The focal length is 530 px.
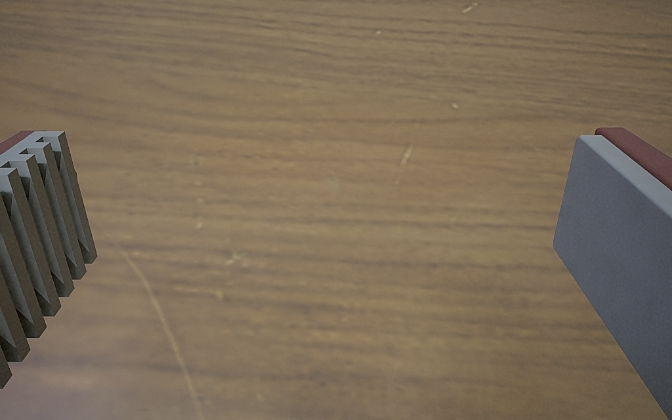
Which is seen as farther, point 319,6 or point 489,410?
point 319,6

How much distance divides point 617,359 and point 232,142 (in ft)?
0.44

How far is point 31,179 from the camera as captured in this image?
0.06 meters

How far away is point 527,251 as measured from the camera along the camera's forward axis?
16.3 cm

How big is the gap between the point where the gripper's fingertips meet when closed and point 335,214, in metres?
0.09

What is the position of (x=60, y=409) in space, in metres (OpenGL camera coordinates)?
(-0.069, -0.050, -0.132)

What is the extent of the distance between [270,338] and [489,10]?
0.16 metres

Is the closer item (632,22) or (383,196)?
(383,196)

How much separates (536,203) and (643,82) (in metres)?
0.08

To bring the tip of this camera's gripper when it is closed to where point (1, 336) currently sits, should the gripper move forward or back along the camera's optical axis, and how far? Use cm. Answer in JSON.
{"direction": "back", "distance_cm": 1.8}

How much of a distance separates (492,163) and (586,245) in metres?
0.11

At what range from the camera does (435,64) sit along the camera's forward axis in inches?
7.92

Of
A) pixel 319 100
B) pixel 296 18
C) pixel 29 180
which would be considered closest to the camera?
pixel 29 180

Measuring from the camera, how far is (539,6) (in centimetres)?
22.2

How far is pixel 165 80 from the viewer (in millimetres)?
189

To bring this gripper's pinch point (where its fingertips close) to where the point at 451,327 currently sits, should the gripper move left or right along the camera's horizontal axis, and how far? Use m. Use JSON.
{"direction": "right", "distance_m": 0.035}

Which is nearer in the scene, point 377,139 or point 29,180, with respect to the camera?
point 29,180

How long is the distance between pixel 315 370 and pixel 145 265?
0.06 metres

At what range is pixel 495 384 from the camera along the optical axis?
0.14 m

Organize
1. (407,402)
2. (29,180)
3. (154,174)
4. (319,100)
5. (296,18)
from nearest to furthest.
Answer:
1. (29,180)
2. (407,402)
3. (154,174)
4. (319,100)
5. (296,18)

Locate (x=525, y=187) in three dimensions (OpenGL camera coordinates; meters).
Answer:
(0.063, 0.008, -0.175)

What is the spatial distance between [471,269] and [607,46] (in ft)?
0.40

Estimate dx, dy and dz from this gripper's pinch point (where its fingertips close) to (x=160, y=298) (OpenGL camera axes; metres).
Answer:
(-0.048, -0.027, -0.072)

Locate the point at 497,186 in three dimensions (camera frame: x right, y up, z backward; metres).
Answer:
(0.054, 0.008, -0.175)

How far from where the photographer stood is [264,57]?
19.8cm

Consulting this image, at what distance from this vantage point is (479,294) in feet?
0.51

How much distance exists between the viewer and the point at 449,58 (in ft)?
0.67
